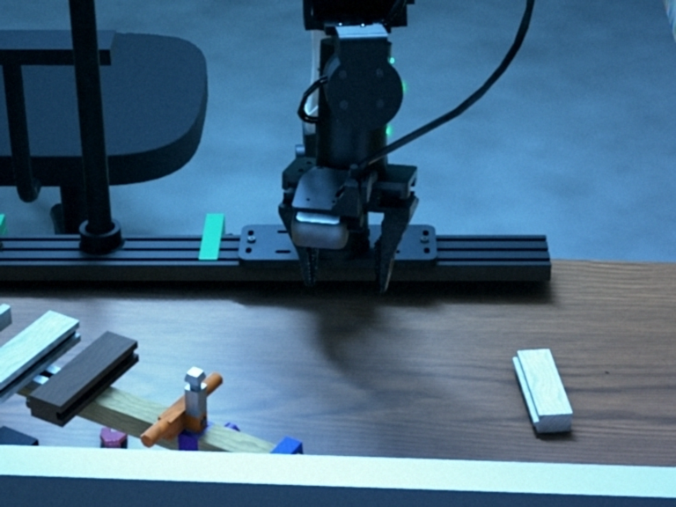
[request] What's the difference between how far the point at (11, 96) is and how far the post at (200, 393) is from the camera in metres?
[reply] 1.1
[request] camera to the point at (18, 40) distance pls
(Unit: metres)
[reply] 2.3
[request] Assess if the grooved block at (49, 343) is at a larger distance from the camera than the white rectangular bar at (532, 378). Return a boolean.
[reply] False
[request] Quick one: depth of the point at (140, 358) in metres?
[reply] 1.5
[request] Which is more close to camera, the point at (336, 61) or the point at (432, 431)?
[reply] point at (336, 61)
